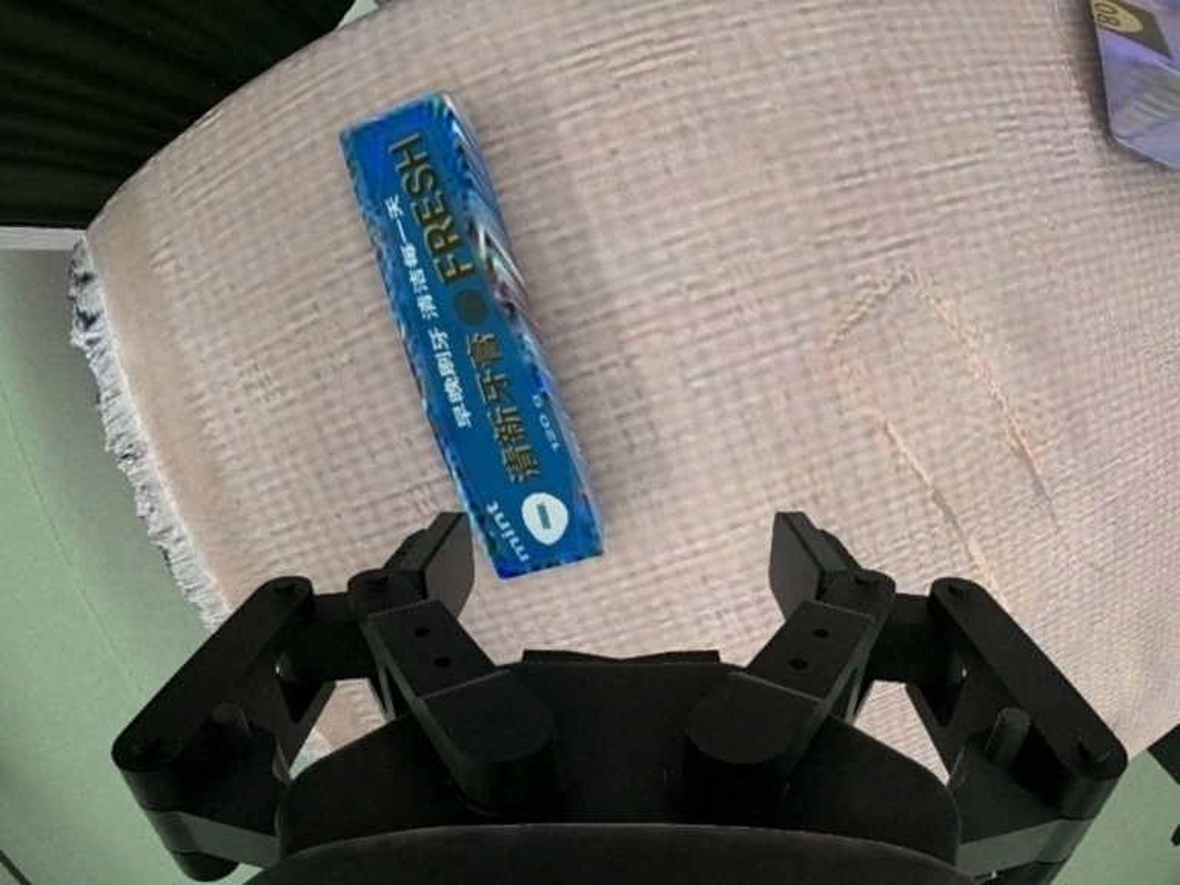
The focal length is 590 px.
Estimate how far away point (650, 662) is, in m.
0.09
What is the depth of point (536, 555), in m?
0.25
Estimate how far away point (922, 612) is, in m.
0.10
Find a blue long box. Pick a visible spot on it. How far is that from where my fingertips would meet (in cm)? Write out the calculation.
Where the fingertips would meet: pixel (621, 542), depth ≈ 15.5 cm
Blue long box: pixel (478, 294), depth ≈ 22.8 cm
Ahead = object depth − fingertip depth = 22.8 − 15.5 = 7.3 cm
Right of the fingertips ≈ -5.3 cm
Down from the fingertips ≈ -8.6 cm
Straight-line distance = √(ahead² + right² + down²) = √(7.3² + (-5.3)² + (-8.6)²) = 12.5 cm
